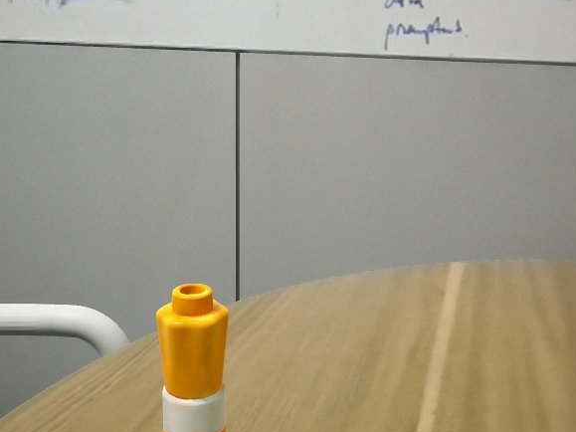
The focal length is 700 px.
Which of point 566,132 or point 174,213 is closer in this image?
point 566,132

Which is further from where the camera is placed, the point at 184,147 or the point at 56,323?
the point at 184,147

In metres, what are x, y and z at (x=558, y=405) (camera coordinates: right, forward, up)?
(0.163, 0.416, -0.114)

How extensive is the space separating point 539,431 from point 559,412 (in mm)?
28

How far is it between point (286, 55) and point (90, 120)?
0.40 meters

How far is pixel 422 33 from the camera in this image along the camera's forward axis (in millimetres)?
1008

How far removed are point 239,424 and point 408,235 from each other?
2.403 ft

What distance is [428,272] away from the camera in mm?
643

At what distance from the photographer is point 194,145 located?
119.5 cm

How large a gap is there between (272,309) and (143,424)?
0.589 feet

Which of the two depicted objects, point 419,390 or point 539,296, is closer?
point 419,390

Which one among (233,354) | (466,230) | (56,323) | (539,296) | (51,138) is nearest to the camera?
(233,354)

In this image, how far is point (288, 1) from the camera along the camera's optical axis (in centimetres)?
107.3

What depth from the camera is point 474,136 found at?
1.01 m

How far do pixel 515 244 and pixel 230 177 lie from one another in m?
0.47

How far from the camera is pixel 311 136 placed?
3.645 feet

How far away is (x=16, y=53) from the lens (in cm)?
128.9

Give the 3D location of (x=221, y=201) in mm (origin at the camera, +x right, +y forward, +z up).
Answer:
(-113, 1201, 25)

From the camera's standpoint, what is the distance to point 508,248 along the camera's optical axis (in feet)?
3.39

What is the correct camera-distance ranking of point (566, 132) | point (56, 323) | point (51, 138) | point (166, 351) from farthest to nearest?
point (51, 138) → point (566, 132) → point (56, 323) → point (166, 351)

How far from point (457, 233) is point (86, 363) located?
2.585ft

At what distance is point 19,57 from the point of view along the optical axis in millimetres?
1288

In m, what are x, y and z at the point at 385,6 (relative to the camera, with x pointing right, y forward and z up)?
(0.143, 1.019, 0.306)
